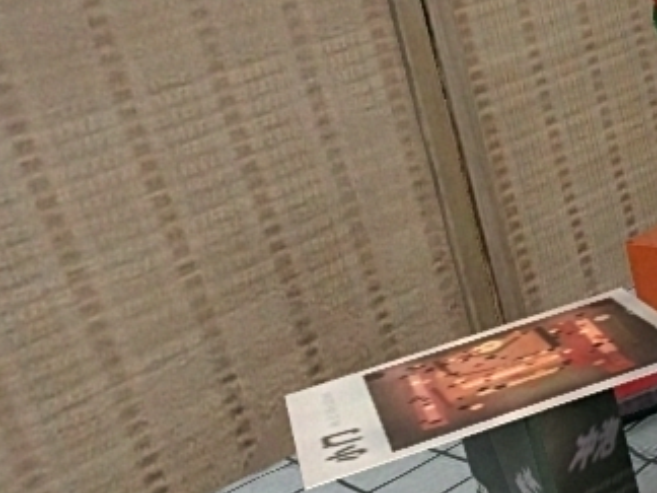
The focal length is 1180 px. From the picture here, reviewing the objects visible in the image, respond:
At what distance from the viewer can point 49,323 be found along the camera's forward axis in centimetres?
62.3

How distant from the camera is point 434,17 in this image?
80.3cm

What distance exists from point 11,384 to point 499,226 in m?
0.375

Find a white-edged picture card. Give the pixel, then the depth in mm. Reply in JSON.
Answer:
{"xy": [609, 337], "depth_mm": 408}

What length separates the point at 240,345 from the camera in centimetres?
69.6

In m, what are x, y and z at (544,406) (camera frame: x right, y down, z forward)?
(0.068, 0.051, 0.367)

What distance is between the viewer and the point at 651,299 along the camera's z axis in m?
0.657

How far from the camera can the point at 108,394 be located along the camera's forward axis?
641mm

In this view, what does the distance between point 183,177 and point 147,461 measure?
16.1 cm

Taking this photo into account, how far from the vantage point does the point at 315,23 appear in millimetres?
746

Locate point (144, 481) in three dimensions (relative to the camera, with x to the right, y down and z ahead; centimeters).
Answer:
(-10.2, 13.1, 65.2)

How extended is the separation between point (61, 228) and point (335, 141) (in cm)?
19.6

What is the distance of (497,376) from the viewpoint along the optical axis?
0.404m

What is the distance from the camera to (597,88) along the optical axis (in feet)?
3.016
